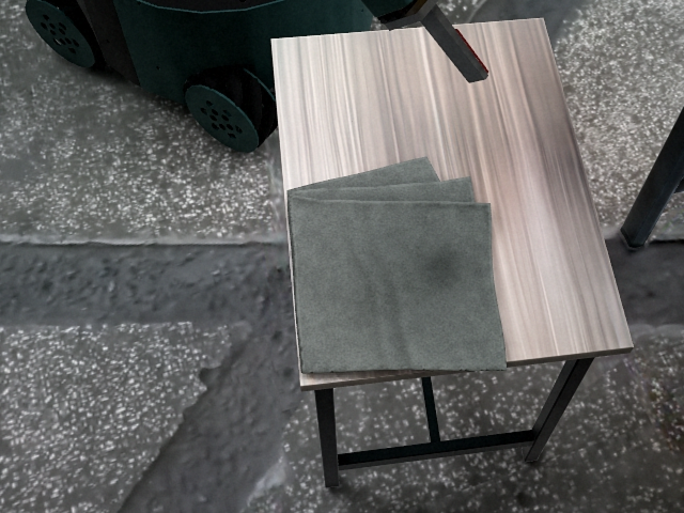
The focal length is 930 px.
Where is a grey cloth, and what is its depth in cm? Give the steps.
Location: (372, 302)
Opposite edges: (292, 277), (492, 261)
Span in the image = √((492 − 292)² + (277 − 261)²) = 201 px
Physical span ≈ 19.0 cm
Depth = focal length × physical span ÷ span in the image = 930 × 19.0 ÷ 201 = 87.9 cm
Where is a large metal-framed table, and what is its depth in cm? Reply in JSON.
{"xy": [674, 180], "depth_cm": 124.0}
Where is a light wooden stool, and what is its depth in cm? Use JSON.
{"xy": [482, 124], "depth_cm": 97.3}
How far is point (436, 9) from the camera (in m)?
0.63
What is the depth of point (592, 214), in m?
0.92
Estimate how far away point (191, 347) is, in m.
1.30
